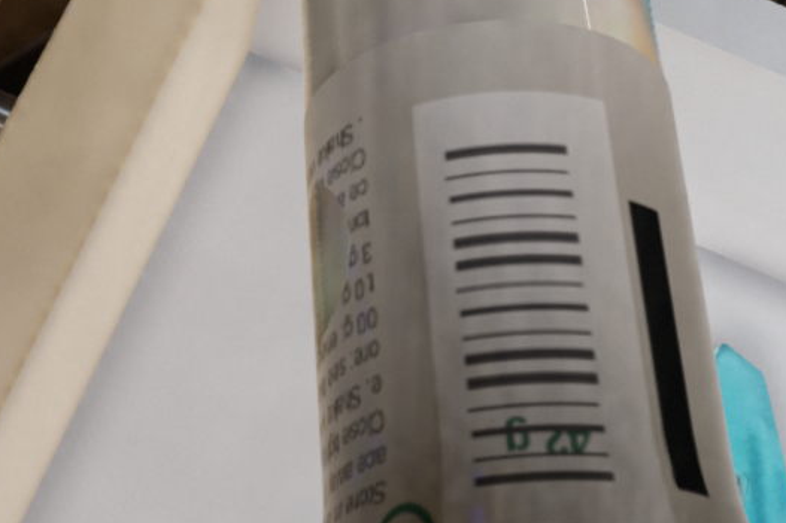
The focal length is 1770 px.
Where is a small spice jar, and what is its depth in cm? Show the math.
Pixel: (482, 46)
Endpoints: (313, 314), (694, 237)
Span in the image = √((694 - 313)² + (314 - 237)²) = 389 px
Physical span ≈ 3.6 cm
Distance = focal length · physical span / span in the image = 1770 · 3.6 / 389 = 16.4 cm
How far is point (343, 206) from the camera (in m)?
0.166
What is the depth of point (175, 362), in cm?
33.1
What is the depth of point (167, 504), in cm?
32.2
